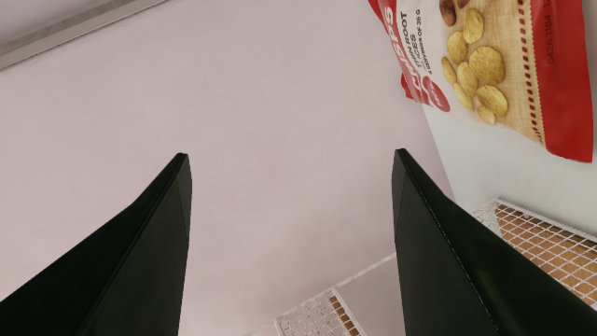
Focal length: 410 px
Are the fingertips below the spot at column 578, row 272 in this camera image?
No.
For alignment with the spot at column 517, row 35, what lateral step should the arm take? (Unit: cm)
Should be 17.0 cm right.
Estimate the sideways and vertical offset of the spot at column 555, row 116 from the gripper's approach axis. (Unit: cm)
It's 21.1 cm right and 6.3 cm down in the gripper's frame.
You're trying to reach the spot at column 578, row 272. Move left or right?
Right, as far as I can tell.
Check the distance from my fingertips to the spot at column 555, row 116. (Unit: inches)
11.8 in, roughly.
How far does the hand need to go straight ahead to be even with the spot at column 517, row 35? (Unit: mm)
Around 215 mm to go.
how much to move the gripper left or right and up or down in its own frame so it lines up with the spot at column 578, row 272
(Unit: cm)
To center the spot at column 578, row 272 on the tool axis, the gripper moves 28.8 cm right and 23.4 cm down.
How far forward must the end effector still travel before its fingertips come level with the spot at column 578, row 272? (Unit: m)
Estimated 0.200 m.
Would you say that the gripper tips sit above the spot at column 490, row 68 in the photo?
No.
